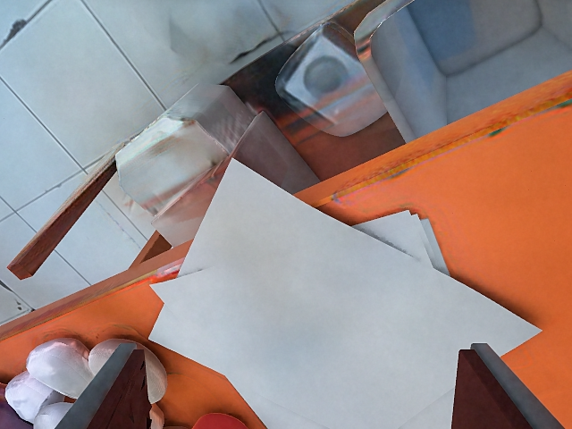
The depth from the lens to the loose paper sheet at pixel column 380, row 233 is 0.352 meters.
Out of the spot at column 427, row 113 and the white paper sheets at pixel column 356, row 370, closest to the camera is the white paper sheets at pixel column 356, row 370.
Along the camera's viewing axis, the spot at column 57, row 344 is 0.504 meters out.
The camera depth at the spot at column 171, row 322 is 0.467 meters.
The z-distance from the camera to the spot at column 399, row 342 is 0.412 meters.
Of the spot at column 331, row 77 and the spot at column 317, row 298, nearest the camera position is the spot at column 317, row 298.
